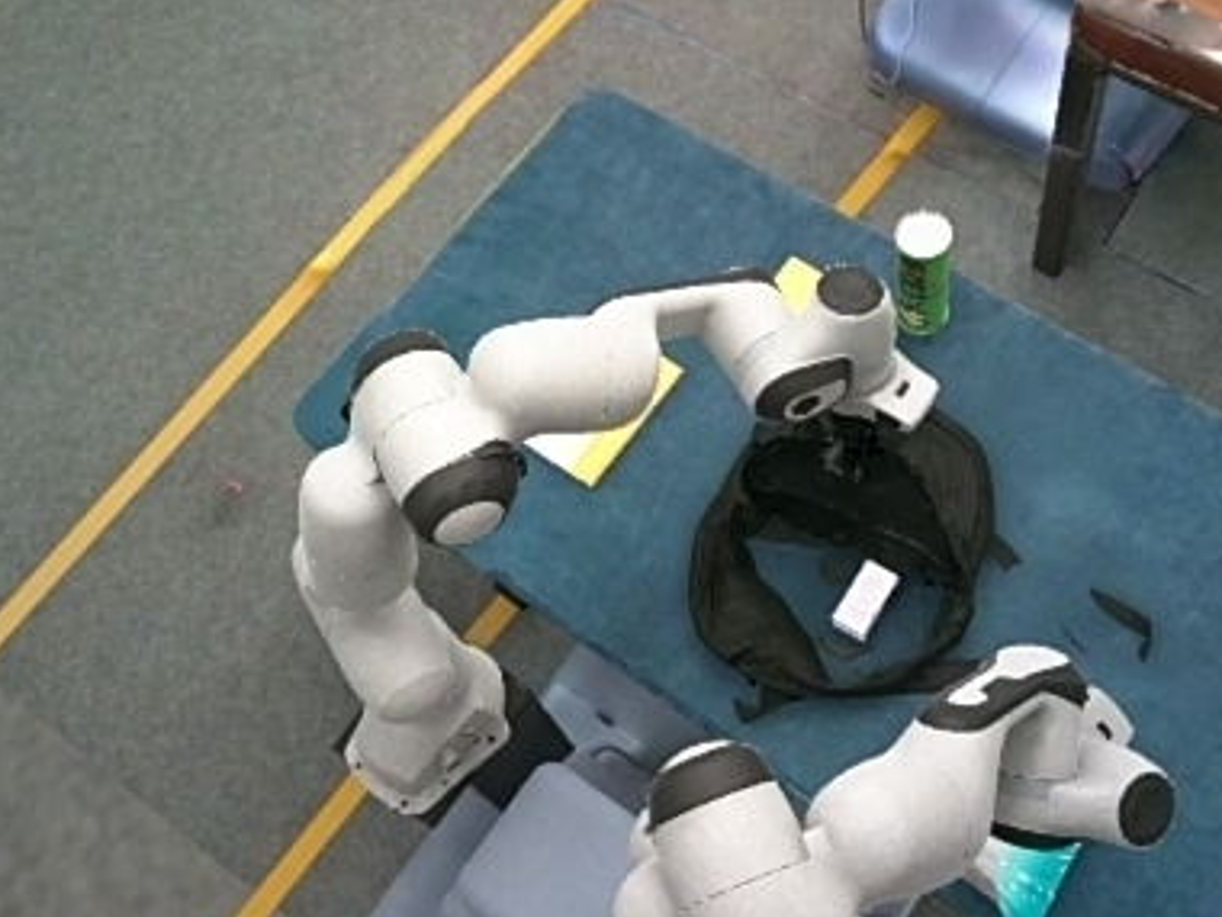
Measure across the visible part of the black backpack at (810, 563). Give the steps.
True size ~ 38.9 cm
Edge pixels: (688, 583), (994, 534)
Size in the image = sqrt((994 - 688)**2 + (583 - 534)**2) = 310 px
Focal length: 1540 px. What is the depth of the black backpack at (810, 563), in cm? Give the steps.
Distance from the camera = focal length * true size / size in the image = 1540 * 38.9 / 310 = 193.2 cm
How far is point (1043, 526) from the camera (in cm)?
195.9
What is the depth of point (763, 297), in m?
1.612
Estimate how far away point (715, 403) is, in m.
2.111
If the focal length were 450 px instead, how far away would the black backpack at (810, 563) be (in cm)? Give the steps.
Distance from the camera = focal length * true size / size in the image = 450 * 38.9 / 310 = 56.5 cm
